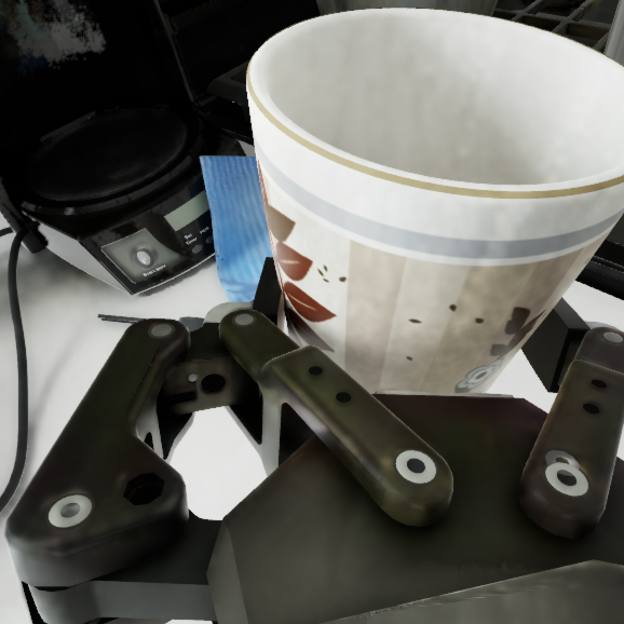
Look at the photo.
<question>Camera-to-point at <136, 153> range?</question>
<answer>approximately 407 millimetres</answer>
<question>If you stretched a string from the point at <346, 524> straight to the point at <464, 174>, how long would it be?</question>
<answer>approximately 122 millimetres</answer>
<question>I want to know how far the point at <513, 376> is from the camera.</question>
<answer>approximately 288 millimetres</answer>
<question>Taking the point at <283, 553> as the closer one, how much farther is the point at <135, 259>?</question>
<answer>approximately 292 millimetres</answer>
<question>What's the depth to the point at <346, 524>?</question>
<answer>approximately 73 millimetres</answer>
